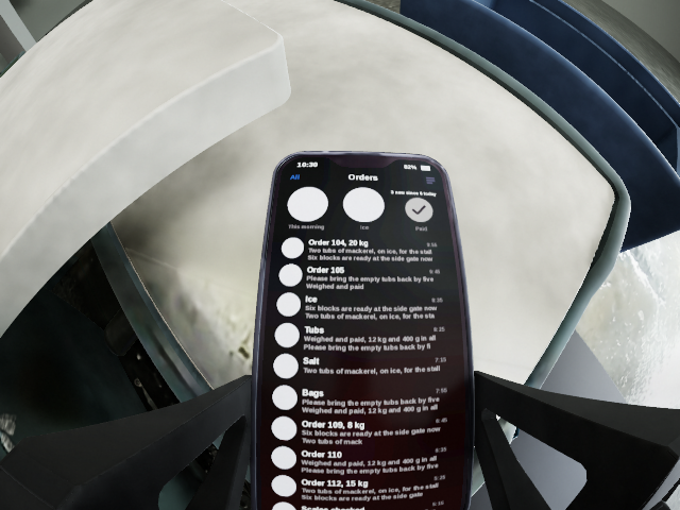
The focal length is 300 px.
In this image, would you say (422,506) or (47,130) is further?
(47,130)

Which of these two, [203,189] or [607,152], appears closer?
[203,189]

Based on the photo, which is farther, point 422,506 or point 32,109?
point 32,109

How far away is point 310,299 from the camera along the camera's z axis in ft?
0.323

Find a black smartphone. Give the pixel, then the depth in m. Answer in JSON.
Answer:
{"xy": [366, 423], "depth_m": 0.083}

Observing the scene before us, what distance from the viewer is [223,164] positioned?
0.208m

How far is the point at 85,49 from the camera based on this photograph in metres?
0.121

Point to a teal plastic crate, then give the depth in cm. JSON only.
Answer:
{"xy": [610, 239], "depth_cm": 18.0}

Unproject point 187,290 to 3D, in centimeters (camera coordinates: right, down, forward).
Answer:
(-9.8, 2.3, 17.6)

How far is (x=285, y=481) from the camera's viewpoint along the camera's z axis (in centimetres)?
7.6

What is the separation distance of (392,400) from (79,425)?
459mm

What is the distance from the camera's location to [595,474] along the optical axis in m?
0.031

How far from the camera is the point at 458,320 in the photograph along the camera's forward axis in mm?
96

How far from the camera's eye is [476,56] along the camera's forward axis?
9.74 inches

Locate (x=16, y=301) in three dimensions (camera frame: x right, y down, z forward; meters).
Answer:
(-0.168, 0.024, 0.090)

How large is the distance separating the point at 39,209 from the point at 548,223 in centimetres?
30.4

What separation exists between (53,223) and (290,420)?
12.5 centimetres

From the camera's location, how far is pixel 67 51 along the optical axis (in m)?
0.126

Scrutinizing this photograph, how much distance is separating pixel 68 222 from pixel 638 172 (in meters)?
0.573
